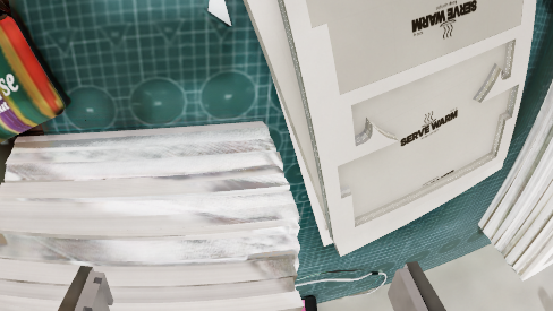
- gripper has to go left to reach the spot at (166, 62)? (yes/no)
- yes
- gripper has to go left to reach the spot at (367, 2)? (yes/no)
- no
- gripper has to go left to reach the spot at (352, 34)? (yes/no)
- no
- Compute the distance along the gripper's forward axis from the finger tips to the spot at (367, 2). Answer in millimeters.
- roughly 186 millimeters
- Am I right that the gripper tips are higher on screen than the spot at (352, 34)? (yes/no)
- no
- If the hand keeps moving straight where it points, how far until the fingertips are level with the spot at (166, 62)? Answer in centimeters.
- roughly 19.7 centimeters
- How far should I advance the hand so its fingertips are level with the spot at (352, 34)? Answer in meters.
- roughly 0.189 meters
